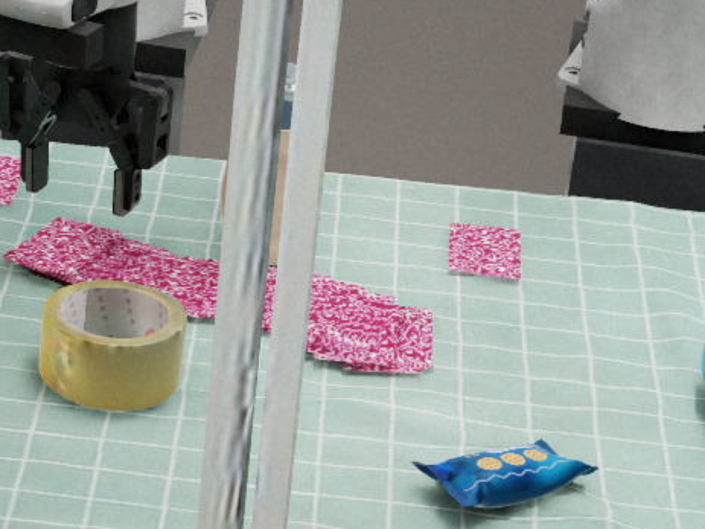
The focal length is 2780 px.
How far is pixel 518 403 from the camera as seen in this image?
1.966m

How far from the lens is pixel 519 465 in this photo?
72.01 inches

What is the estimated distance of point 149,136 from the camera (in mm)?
2003

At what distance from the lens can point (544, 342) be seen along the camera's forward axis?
205.3 cm

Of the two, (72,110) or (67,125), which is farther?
(67,125)

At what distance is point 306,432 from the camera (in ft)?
6.224

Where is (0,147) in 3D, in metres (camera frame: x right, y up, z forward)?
(-0.284, 0.095, 2.248)

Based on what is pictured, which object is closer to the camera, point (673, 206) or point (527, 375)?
point (527, 375)

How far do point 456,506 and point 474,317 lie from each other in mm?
272

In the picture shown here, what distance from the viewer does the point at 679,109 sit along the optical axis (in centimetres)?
237.5

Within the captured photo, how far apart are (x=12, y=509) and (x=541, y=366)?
443 millimetres

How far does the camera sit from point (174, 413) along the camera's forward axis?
1898mm

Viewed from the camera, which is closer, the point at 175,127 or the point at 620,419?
the point at 620,419

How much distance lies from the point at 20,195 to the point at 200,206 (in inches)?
5.55

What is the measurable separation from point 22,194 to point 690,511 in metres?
0.618

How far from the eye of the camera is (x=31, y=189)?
206.9 cm

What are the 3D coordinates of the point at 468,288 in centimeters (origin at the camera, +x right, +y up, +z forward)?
(8.8, -1.8, 211.5)

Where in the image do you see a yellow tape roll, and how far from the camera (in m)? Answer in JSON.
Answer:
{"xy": [124, 343], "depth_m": 1.871}

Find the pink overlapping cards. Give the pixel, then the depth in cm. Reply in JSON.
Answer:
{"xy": [140, 264], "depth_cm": 208.3}

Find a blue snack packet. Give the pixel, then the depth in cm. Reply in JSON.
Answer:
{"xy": [495, 473], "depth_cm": 181.6}
